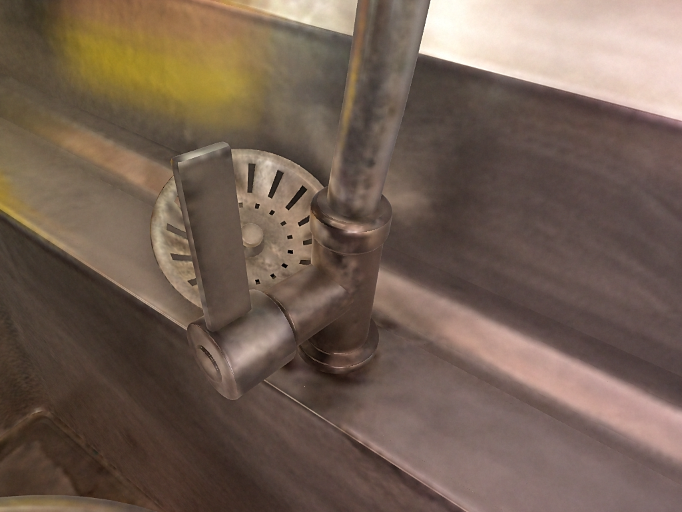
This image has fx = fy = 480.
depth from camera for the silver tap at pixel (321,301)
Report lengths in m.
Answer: 0.147 m.
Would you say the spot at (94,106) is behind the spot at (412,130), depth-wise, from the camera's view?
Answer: Yes.
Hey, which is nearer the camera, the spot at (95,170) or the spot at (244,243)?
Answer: The spot at (244,243).
